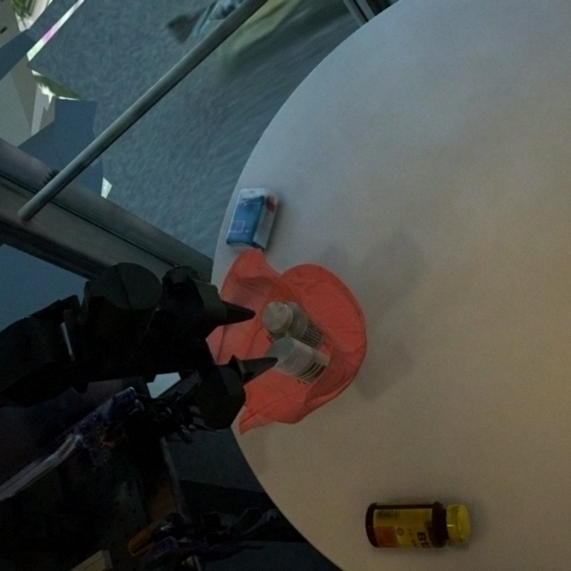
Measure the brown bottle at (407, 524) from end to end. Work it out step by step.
Actual size ≈ 9.0 cm
Edges: (365, 524), (446, 524)
Apparent size = 446 - 365 = 81 px
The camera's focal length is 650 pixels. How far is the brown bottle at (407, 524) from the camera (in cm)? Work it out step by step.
Depth = focal length * actual size / apparent size = 650 * 9.0 / 81 = 72.2 cm
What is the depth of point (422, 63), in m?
0.968
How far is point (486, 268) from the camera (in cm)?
81.5
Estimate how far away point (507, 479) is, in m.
0.724
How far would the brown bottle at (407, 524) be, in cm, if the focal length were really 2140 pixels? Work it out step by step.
Depth = focal length * actual size / apparent size = 2140 * 9.0 / 81 = 237.8 cm
